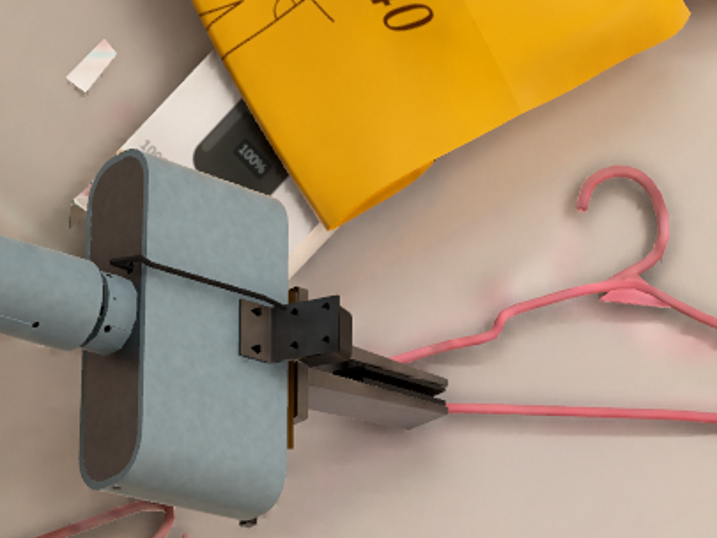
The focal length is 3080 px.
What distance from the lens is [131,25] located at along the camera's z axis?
1.583m

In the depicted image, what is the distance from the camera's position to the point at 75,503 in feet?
4.878

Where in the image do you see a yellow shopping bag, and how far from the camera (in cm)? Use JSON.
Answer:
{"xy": [370, 62], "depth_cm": 151.7}

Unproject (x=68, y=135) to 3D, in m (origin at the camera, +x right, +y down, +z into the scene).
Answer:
(-0.147, -0.068, 1.560)

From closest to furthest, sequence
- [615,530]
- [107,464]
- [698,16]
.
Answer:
[107,464] → [615,530] → [698,16]

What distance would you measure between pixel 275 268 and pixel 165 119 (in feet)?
0.471

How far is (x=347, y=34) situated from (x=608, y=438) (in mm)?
236

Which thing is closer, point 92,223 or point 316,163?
point 92,223

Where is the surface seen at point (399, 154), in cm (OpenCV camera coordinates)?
(2.0, -5.5, 149.7)

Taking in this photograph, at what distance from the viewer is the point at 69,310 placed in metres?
1.342

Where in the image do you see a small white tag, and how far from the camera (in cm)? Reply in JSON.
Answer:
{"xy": [96, 61], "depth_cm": 157.3}

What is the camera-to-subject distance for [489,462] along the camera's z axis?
1.491 meters

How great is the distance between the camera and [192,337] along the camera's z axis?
1.375 m

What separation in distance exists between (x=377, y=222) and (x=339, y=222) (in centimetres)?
4.3

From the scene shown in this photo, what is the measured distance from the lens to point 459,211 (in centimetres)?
154.0

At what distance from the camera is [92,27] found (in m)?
1.583

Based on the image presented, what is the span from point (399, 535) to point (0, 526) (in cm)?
19.2

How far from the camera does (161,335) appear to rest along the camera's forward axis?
4.472 feet

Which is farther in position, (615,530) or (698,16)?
(698,16)
